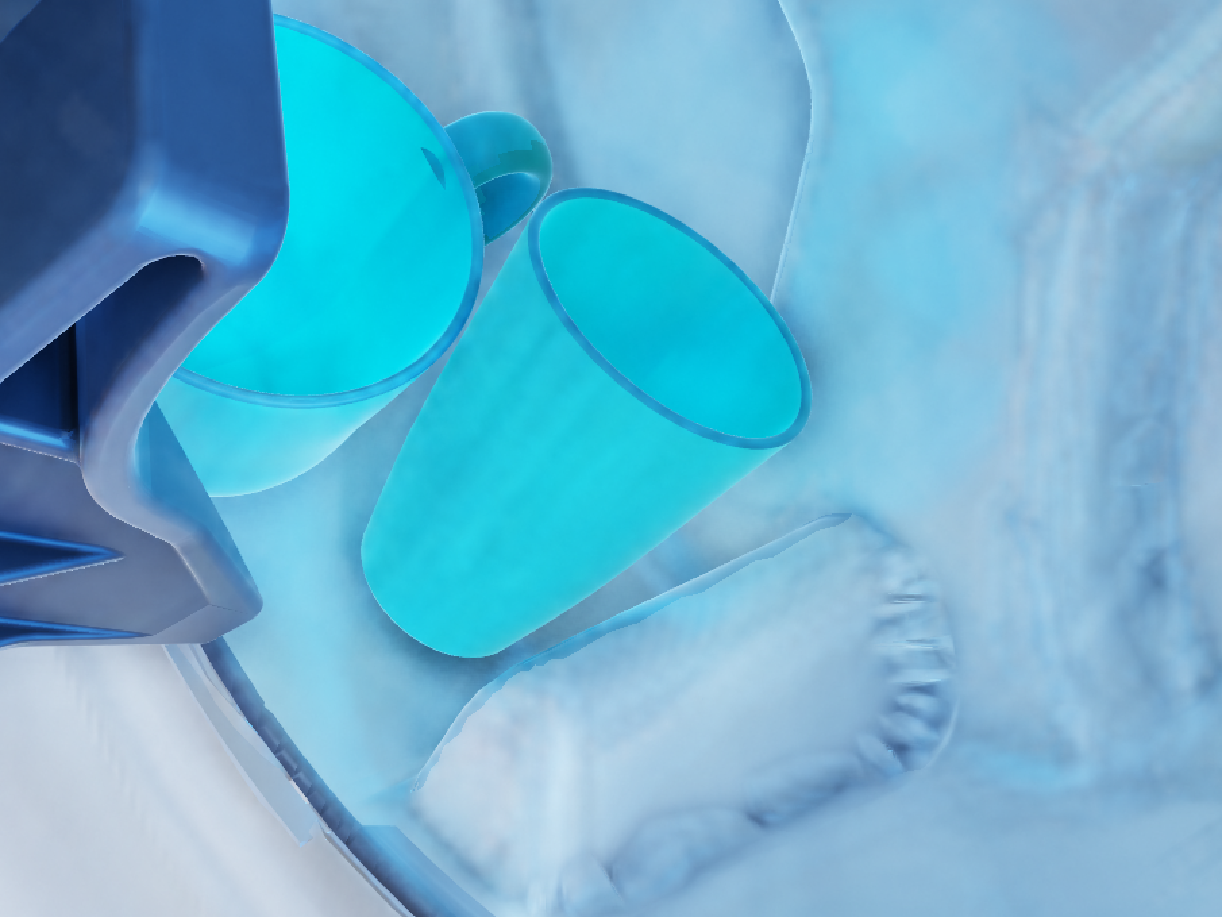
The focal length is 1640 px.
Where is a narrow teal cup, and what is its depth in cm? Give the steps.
Position in the image: (656, 374)
Edges: (474, 657), (712, 243)
Size in pixels = sqrt((712 - 474)^2 + (657 - 243)^2) = 478 px
Real size: about 6.0 cm
Depth = focal length * real size / size in pixels = 1640 * 6.0 / 478 = 20.6 cm
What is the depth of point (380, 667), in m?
0.22
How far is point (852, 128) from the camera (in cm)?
19.8
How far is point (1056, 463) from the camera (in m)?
0.19
